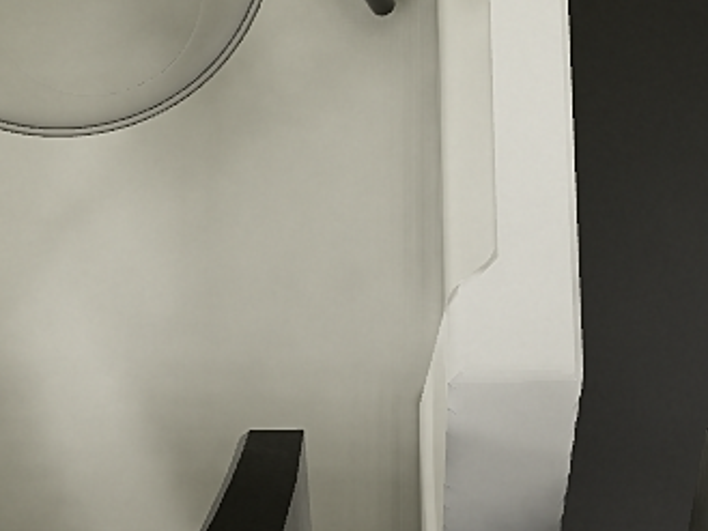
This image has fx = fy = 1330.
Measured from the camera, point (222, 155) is 26.1cm away.
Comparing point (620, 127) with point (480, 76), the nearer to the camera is point (480, 76).
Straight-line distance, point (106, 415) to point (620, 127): 11.4cm.
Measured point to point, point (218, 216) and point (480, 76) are 10.9cm apart.
